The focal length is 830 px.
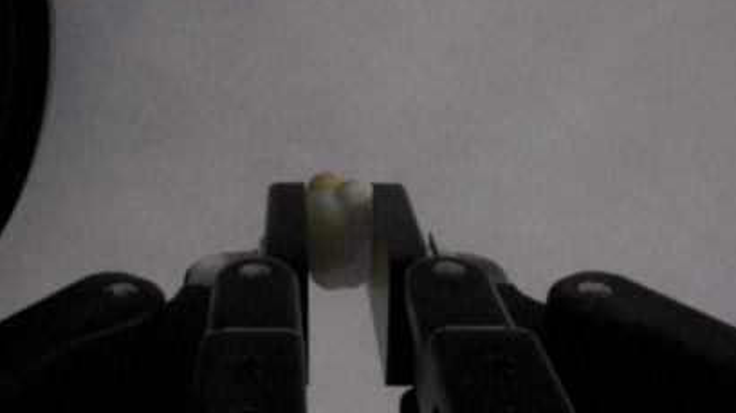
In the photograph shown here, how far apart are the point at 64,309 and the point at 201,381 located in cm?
3.0

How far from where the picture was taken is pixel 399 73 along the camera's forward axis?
21.9cm

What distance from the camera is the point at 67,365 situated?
10.0cm

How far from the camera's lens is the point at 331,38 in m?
0.214

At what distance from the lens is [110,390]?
0.358 ft

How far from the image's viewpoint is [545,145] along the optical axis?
0.231m

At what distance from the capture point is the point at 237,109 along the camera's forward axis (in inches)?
8.60

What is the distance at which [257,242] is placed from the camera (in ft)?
0.765

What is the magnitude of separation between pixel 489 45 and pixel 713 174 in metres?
0.073

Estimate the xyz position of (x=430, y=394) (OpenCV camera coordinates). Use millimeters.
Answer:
(7, 21, 97)

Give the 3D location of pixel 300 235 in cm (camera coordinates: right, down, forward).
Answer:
(-1.1, 0.5, 13.6)

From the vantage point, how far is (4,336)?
3.90 inches

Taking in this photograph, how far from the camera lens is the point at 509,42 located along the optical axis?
219 mm

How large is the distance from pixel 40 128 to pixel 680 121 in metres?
0.166

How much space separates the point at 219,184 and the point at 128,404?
0.120m

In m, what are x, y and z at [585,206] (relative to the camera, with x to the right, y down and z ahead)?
(0.060, 0.000, 0.239)

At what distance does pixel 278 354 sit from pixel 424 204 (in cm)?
14.7
